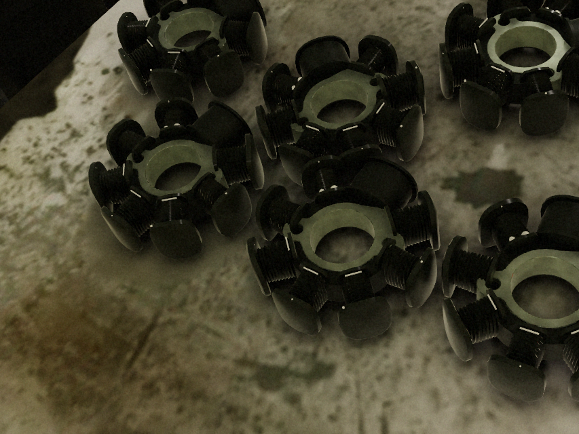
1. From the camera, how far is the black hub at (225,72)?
17.7 in
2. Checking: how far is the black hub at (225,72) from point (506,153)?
6.1 in
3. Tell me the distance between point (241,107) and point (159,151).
2.4 in
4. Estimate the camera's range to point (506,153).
15.9 in
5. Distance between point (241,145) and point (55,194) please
4.2 in
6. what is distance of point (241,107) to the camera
17.9 in
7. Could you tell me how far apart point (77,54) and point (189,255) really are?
7.2 in
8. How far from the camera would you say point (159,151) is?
16.5 in
